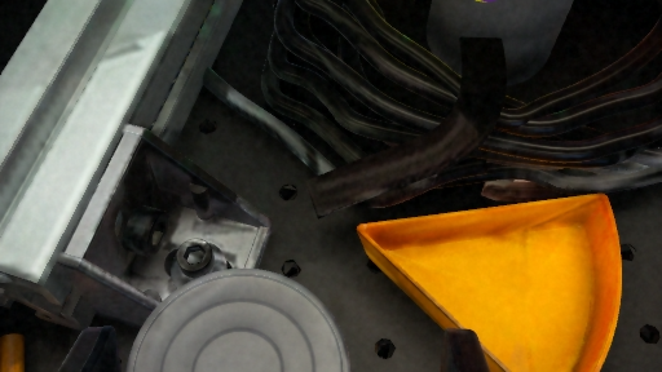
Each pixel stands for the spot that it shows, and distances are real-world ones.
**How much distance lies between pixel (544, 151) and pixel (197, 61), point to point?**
around 11.0 cm

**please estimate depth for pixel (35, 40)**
around 20.4 cm

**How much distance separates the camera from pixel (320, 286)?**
around 21.4 cm

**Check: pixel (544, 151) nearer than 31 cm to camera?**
yes

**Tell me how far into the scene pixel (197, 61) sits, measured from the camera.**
around 23.3 cm

